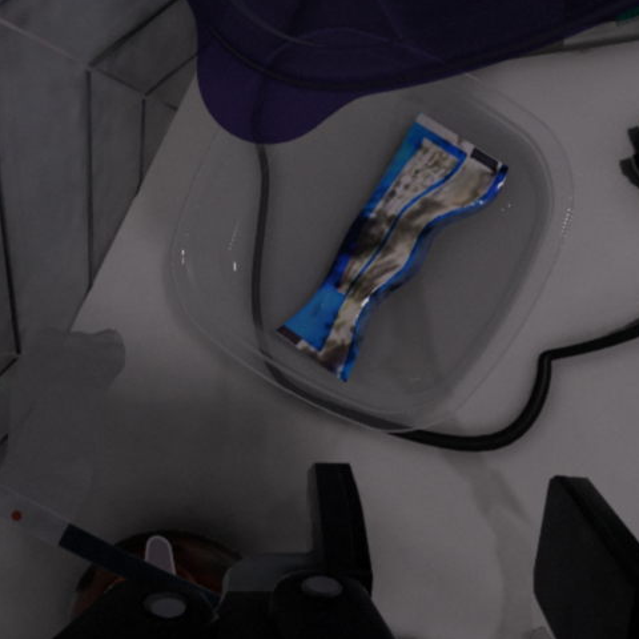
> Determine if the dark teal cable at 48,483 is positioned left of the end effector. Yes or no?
yes
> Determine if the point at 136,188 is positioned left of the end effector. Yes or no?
yes
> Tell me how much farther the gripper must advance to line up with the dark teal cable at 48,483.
roughly 7.5 inches
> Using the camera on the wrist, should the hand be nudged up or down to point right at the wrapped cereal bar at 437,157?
up
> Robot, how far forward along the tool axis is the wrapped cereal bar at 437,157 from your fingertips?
roughly 13.1 inches
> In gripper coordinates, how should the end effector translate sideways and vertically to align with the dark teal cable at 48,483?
4.3 inches left; 3.2 inches down
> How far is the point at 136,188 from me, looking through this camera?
roughly 21.5 inches
